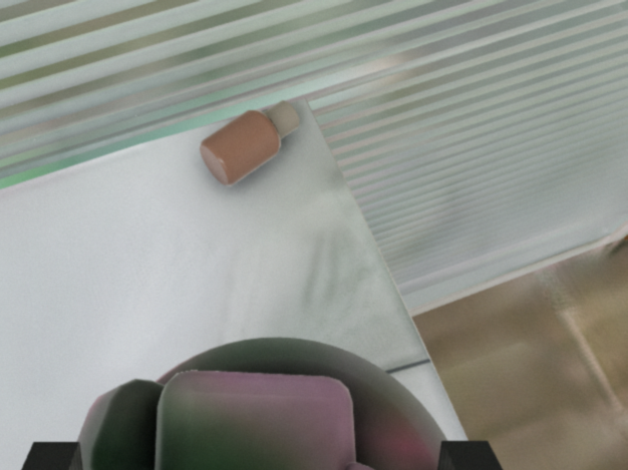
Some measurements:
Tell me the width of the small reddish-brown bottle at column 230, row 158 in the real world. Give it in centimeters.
~2.9 cm

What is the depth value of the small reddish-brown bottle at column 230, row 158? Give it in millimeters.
~368 mm

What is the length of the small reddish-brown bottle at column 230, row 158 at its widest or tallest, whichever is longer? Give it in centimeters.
~4.4 cm

